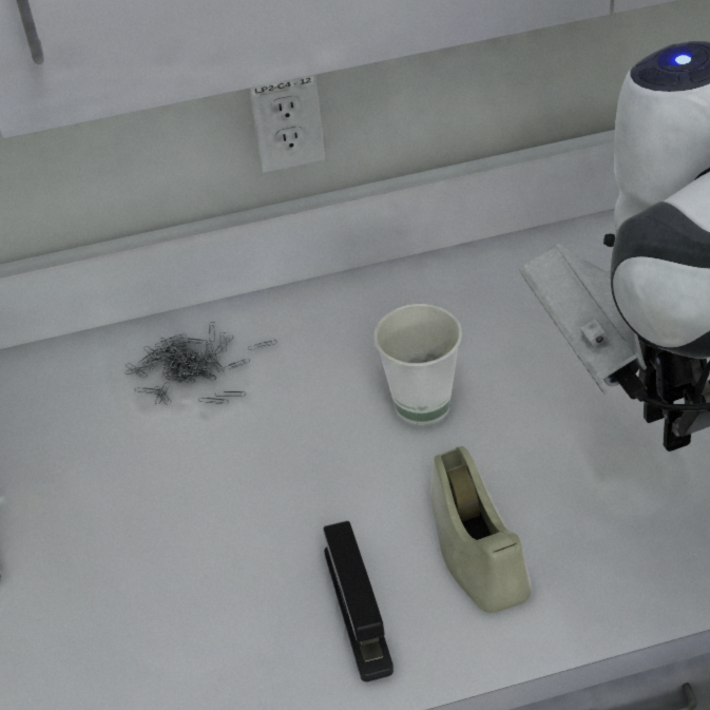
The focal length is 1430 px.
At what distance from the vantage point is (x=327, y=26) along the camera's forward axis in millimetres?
1130

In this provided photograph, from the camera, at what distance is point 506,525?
139.1cm

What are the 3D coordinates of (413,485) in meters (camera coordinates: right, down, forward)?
(0.058, 0.132, 1.437)

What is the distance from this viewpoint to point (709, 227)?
847mm

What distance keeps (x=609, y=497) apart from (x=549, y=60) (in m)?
0.503

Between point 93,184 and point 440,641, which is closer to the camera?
point 440,641

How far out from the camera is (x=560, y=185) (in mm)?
1680

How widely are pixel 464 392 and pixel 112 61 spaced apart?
0.580m

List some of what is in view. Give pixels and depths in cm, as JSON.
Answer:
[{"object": "black stapler", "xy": [340, 554], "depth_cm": 131.5}, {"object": "white cup", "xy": [421, 329], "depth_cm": 148.6}, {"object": "tape dispenser", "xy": [454, 497], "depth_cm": 135.1}]

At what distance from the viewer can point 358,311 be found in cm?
163.0

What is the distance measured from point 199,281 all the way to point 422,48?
1.810 feet

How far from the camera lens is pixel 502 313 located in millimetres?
1609

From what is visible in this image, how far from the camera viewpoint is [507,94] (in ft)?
5.266

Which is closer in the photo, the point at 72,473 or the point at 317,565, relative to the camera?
the point at 317,565

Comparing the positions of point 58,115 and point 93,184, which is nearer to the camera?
point 58,115

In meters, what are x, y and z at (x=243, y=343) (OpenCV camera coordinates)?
(-0.125, -0.013, 1.607)

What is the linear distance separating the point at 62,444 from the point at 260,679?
0.376 metres

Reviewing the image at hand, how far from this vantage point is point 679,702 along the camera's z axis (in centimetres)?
141.4
